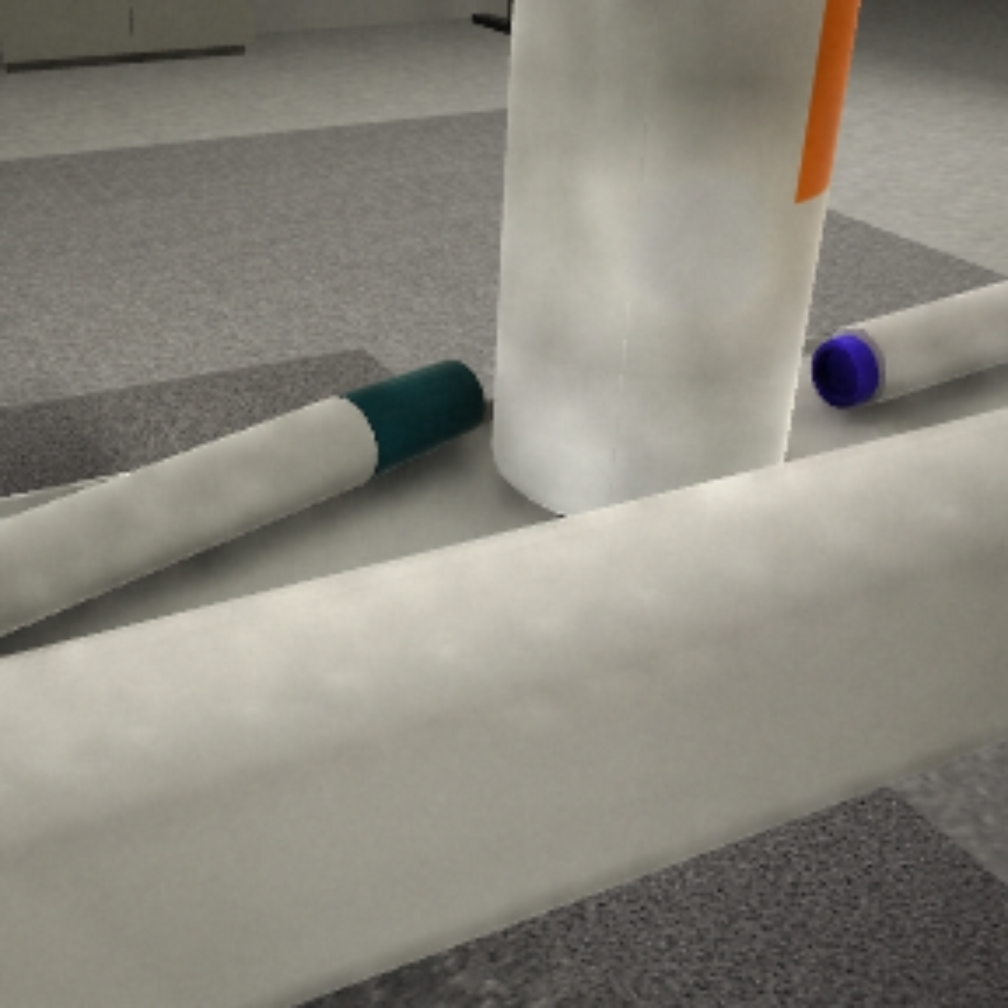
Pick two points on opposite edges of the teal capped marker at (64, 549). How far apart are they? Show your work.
True span ≈ 1.5 cm
Edges: (48, 504), (83, 598)
Span in pixels = √((83 − 48)² + (598 − 504)²) = 100 px
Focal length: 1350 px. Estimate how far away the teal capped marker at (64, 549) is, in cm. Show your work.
Depth = focal length × true span / span in pixels = 1350 × 1.5 / 100 = 20.2 cm
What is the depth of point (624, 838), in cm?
18.7
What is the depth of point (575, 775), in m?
0.18
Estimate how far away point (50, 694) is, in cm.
14.7
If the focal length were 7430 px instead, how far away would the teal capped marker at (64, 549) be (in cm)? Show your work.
Depth = focal length × true span / span in pixels = 7430 × 1.5 / 100 = 111.5 cm
